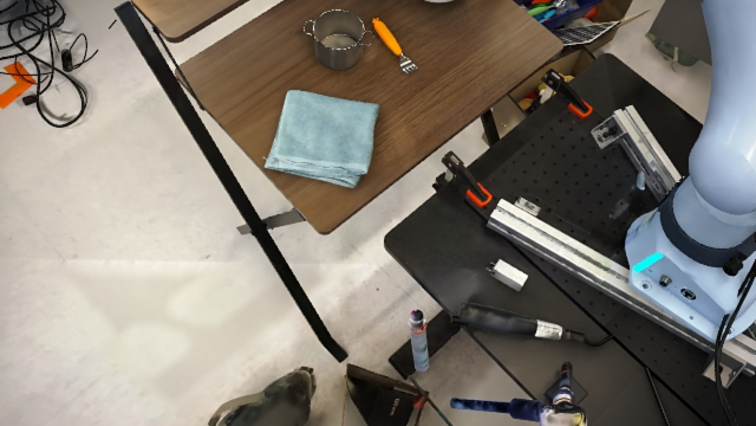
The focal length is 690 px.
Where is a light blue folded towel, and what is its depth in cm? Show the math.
Pixel: (343, 141)
Opposite edges: (277, 125), (373, 148)
Size in the image = √((373 - 277)² + (148 - 125)²) = 99 px
Actual size ≈ 17.6 cm
Distance from the camera = focal length × actual size / size in the image = 690 × 17.6 / 99 = 122.7 cm
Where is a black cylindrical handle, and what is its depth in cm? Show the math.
Pixel: (495, 320)
Opposite edges: (458, 313), (584, 332)
Size in the image = √((584 - 458)² + (332 - 313)²) = 127 px
Actual size ≈ 19.8 cm
Distance from the camera = focal length × actual size / size in the image = 690 × 19.8 / 127 = 107.6 cm
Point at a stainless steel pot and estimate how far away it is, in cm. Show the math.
Pixel: (346, 30)
Opposite edges: (327, 11), (354, 66)
Size in the image = √((354 - 327)² + (66 - 11)²) = 61 px
Actual size ≈ 11.2 cm
Distance from the camera = focal length × actual size / size in the image = 690 × 11.2 / 61 = 126.7 cm
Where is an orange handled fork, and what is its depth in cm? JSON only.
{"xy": [395, 45], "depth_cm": 133.4}
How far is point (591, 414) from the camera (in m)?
1.034
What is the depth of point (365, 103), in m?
1.262
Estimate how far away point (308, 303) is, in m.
1.649
